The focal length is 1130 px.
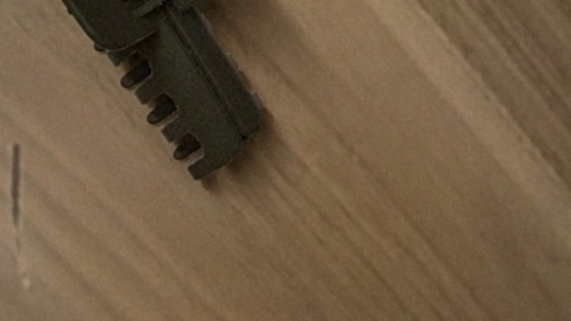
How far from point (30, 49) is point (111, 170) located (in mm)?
39

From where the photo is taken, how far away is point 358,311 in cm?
32.2

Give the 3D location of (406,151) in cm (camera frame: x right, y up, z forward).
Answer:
(3.5, 0.3, 32.9)

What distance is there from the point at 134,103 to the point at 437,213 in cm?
9.4

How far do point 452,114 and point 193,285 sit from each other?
0.301 ft

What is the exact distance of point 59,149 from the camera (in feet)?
0.99

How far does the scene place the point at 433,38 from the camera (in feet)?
1.10

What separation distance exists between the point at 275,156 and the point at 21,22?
79mm

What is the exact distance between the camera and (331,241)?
321mm

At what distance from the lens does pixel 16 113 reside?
301mm

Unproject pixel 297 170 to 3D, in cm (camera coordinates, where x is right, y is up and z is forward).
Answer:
(0.3, -0.3, 32.0)

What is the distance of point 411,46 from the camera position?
0.33m

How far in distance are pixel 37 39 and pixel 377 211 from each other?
0.351ft

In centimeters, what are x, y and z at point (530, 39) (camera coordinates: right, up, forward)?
(7.4, 3.7, 34.3)

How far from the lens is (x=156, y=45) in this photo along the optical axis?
0.28 m

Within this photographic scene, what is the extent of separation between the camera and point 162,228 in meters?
0.31

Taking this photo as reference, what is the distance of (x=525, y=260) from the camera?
0.34m
